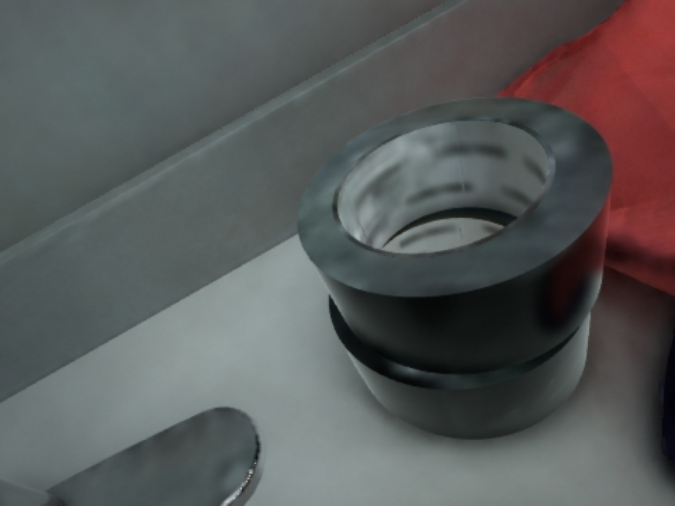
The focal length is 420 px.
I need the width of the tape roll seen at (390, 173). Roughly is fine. about 0.10 metres
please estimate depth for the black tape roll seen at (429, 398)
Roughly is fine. about 0.17 metres
